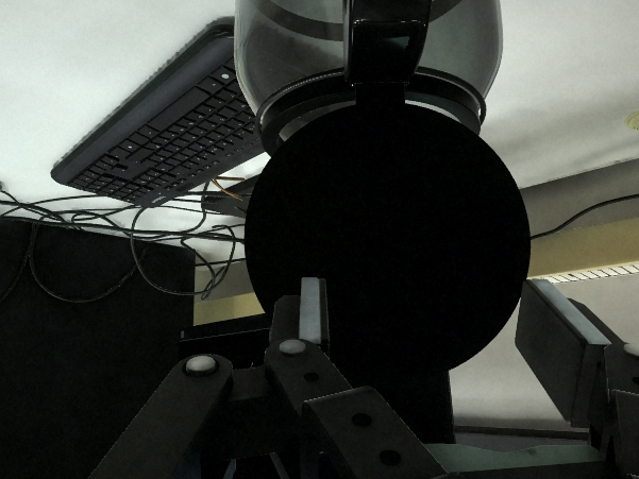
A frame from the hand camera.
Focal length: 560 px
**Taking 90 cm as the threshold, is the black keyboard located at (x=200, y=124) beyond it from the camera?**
no

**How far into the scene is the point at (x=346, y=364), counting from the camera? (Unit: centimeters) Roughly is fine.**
22 cm

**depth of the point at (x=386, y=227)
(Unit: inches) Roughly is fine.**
9 in

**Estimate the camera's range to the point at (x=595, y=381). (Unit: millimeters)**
124 mm

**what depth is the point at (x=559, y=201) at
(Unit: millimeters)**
852 mm

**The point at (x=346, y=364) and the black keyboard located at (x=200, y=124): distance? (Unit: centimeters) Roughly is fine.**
41 cm

